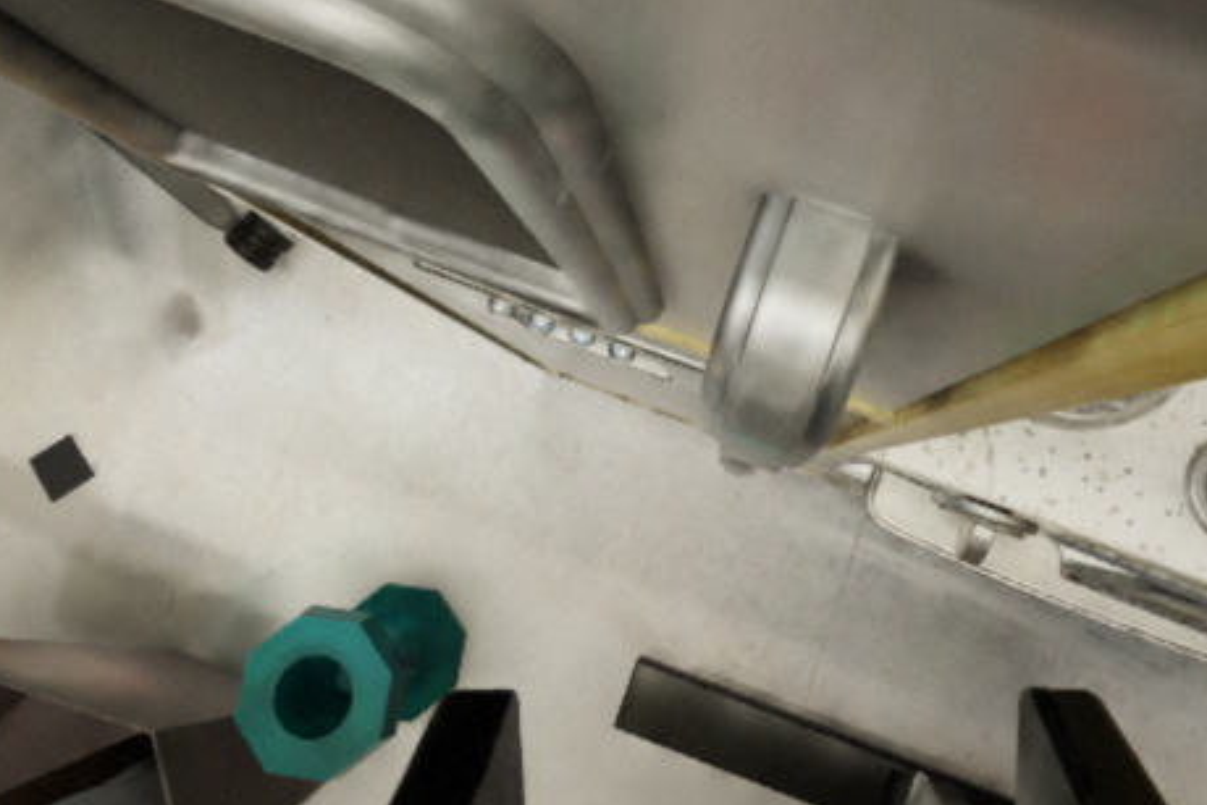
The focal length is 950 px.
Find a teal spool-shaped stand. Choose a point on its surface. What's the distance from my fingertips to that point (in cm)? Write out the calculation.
Where the fingertips would meet: at (766, 768), depth: about 8.9 cm
Teal spool-shaped stand: at (284, 717), depth: about 77.9 cm
Ahead = object depth - fingertip depth = 77.9 - 8.9 = 69.0 cm
Right of the fingertips: about -36.4 cm
Down from the fingertips: about 32.4 cm
Total distance = sqrt(ahead^2 + right^2 + down^2) = sqrt(69.0^2 + (-36.4)^2 + 32.4^2) = 84.5 cm
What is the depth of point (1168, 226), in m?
0.085
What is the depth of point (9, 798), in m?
0.661
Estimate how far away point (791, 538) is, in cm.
100.1
